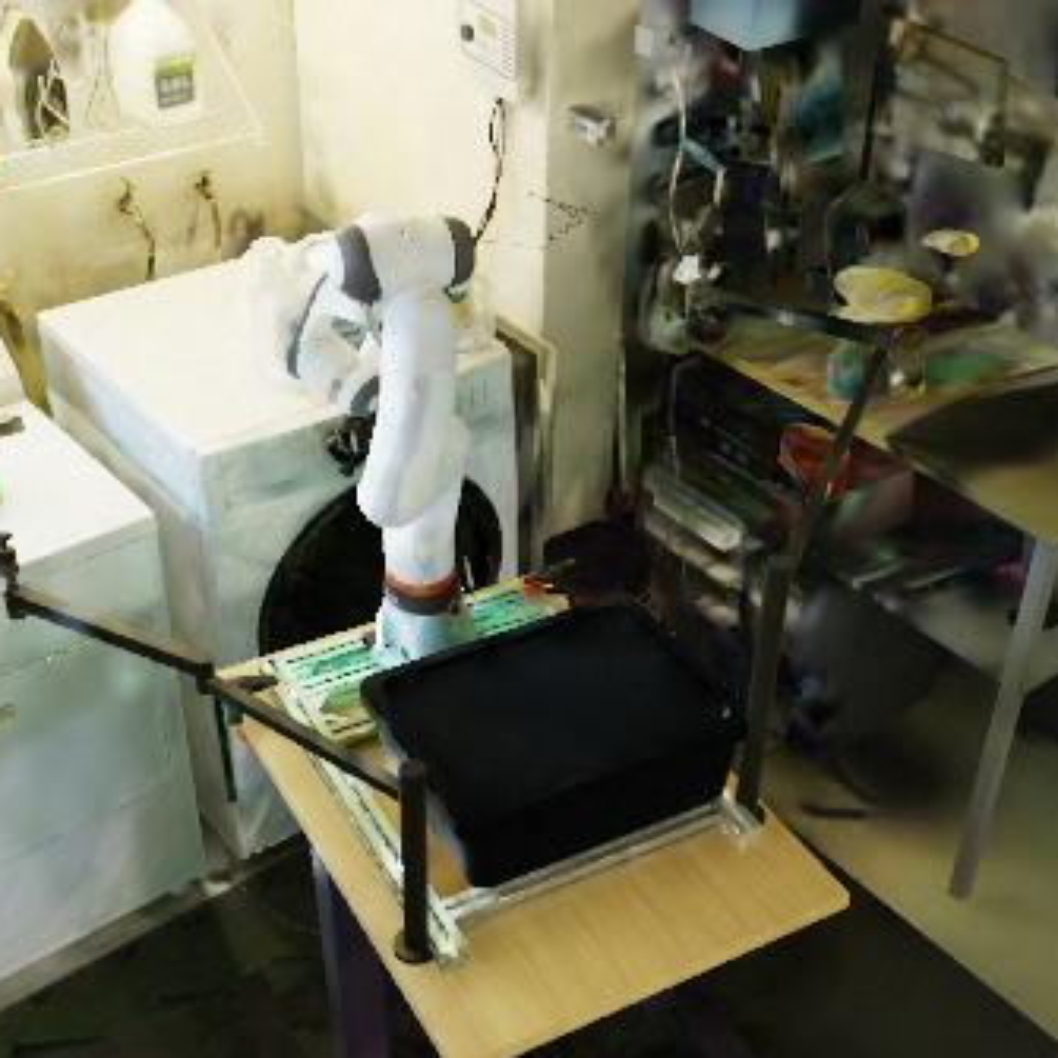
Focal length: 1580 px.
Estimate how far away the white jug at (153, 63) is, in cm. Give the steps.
Actual span ≈ 17.1 cm
Edge pixels: (114, 68), (198, 58)
Span in the image = sqrt((198 - 114)^2 + (68 - 58)^2) = 85 px
Depth = focal length * actual span / span in the image = 1580 * 17.1 / 85 = 317.9 cm
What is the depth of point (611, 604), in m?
2.471
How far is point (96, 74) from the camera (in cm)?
330.2
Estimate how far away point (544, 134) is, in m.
2.972
